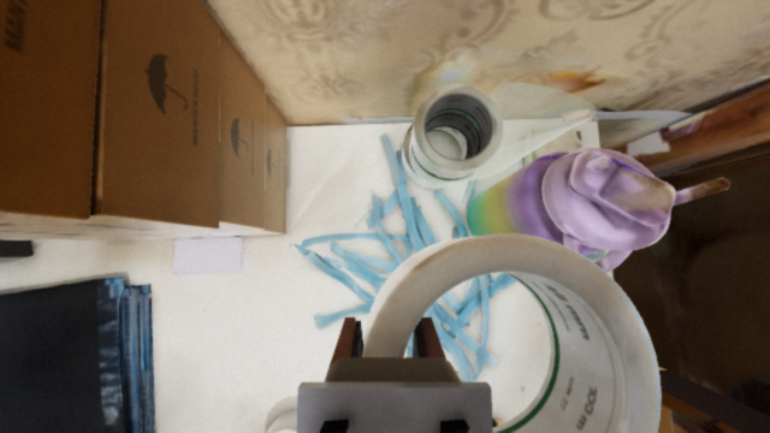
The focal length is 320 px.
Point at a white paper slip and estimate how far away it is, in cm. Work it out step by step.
Pixel: (231, 247)
Endpoints: (174, 254), (241, 254)
Span in the image = 241 − 174 = 67 px
Physical span ≈ 10.8 cm
Depth = focal length × physical span / span in the image = 320 × 10.8 / 67 = 51.6 cm
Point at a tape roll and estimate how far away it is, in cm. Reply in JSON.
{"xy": [598, 392], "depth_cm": 12.1}
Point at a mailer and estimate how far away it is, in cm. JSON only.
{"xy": [146, 366], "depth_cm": 49.2}
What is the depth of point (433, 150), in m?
0.378
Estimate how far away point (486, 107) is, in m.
0.382
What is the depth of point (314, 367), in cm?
49.3
